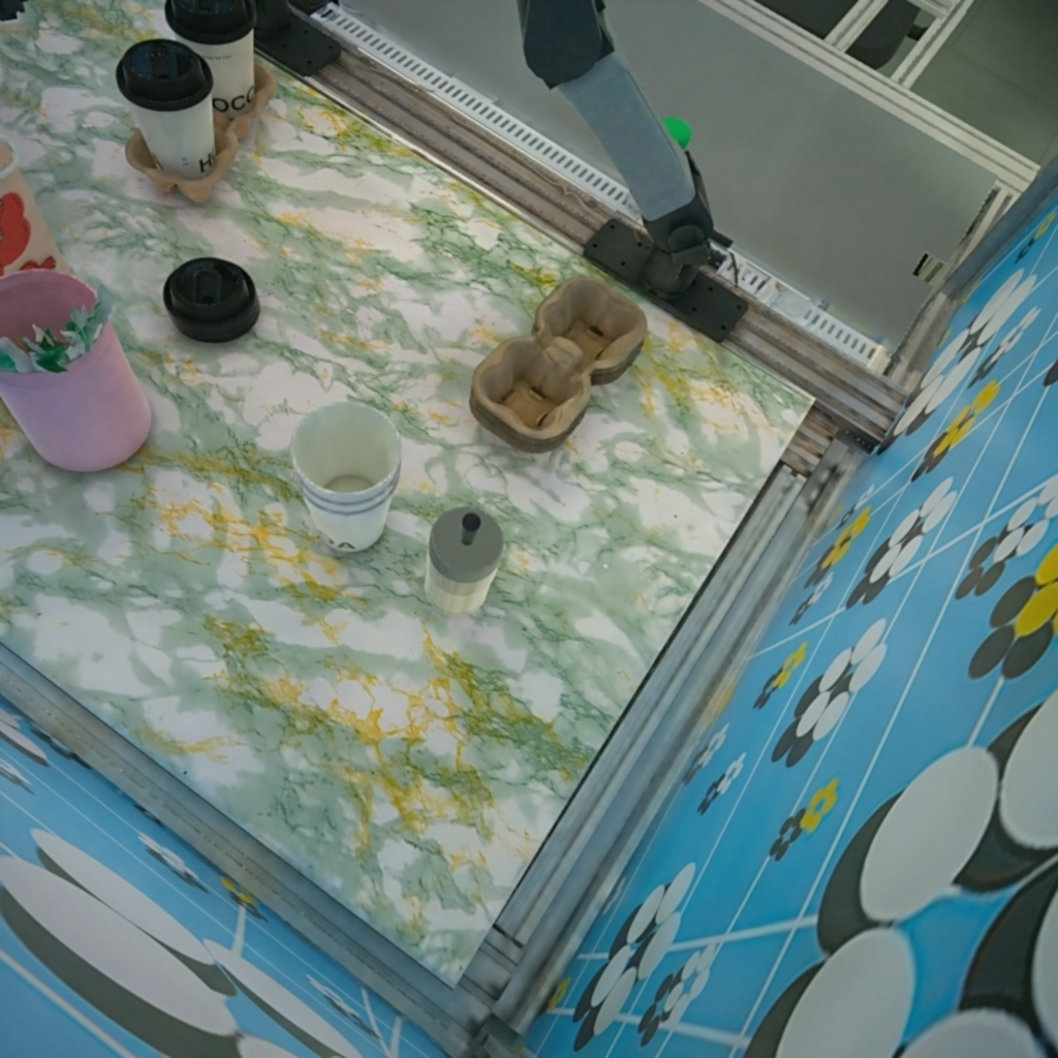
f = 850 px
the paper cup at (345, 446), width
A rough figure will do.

9 cm

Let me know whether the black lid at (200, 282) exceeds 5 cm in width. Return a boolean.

True

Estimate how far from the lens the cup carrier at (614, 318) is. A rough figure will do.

91 cm

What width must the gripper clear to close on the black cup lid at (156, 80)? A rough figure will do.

9 cm

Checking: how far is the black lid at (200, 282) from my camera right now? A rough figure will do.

85 cm

